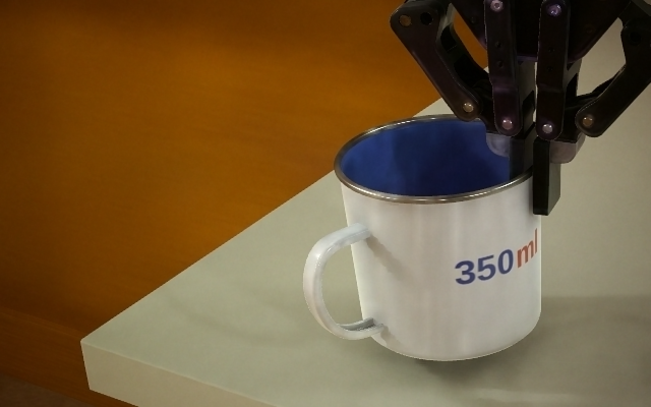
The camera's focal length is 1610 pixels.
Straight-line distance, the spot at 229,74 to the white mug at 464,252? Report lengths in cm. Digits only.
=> 113
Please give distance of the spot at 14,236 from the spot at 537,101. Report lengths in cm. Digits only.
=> 159
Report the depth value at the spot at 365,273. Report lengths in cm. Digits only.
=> 75
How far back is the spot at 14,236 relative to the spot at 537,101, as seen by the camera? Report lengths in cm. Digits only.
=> 150
